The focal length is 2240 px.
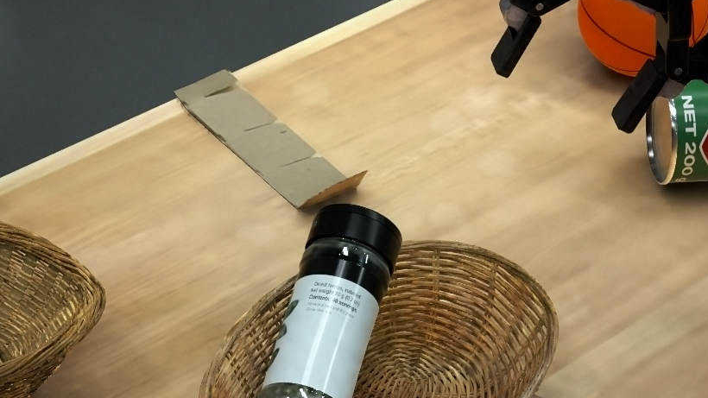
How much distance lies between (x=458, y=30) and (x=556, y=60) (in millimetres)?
74

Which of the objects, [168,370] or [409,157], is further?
[409,157]

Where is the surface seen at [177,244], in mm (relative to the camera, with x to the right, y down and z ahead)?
(-104, 27, 1317)

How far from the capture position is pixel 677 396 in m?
1.210

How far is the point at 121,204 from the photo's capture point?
135.0cm

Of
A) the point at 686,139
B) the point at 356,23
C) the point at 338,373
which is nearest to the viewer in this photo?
the point at 338,373

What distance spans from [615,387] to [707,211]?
0.608ft

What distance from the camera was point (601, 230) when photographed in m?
1.339

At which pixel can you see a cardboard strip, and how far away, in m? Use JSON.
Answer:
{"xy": [295, 164], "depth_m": 1.389}

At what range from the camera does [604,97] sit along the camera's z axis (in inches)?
57.67

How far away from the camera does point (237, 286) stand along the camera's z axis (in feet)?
4.213

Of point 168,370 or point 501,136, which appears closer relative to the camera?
point 168,370

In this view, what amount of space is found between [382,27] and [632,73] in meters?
0.181

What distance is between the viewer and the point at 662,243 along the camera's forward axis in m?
1.329

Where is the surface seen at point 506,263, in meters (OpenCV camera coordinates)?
(0.082, 0.035, 1.206)

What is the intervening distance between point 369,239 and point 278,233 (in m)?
0.170

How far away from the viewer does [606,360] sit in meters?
1.234

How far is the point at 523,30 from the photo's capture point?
1.147m
